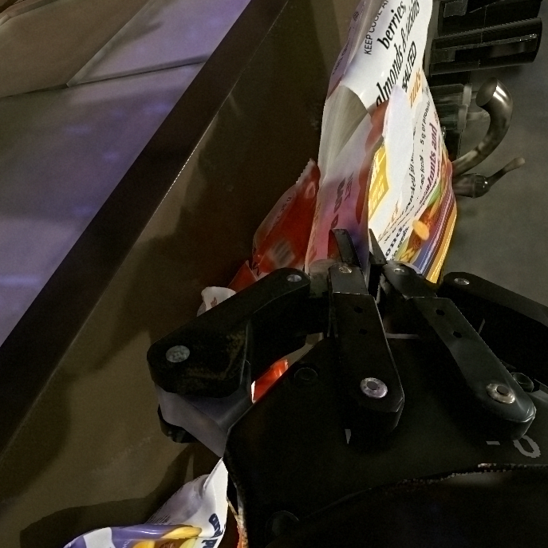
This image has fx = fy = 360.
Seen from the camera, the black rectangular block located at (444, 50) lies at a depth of 102.0 centimeters.
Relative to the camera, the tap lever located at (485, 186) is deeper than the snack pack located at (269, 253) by 57.4 centimeters.
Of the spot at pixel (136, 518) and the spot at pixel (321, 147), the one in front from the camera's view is the spot at pixel (136, 518).
